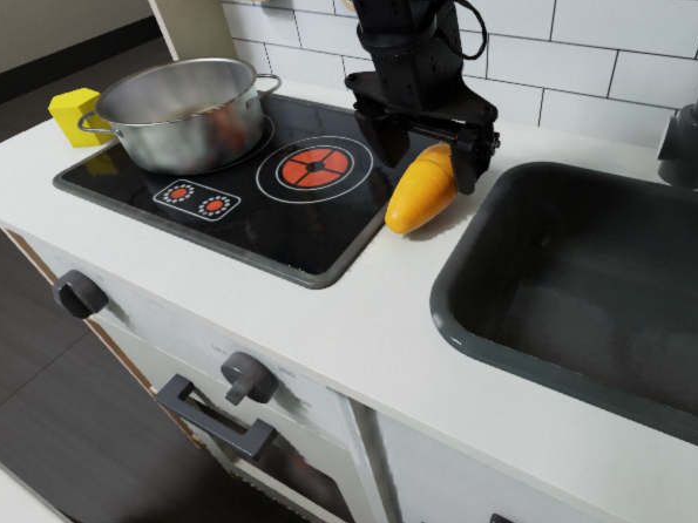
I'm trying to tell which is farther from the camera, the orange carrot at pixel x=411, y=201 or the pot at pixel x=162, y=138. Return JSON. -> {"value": "pot"}
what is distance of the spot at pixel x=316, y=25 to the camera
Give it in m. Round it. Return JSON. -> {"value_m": 0.43}
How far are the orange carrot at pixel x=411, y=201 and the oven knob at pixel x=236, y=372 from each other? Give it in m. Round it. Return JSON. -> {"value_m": 0.15}
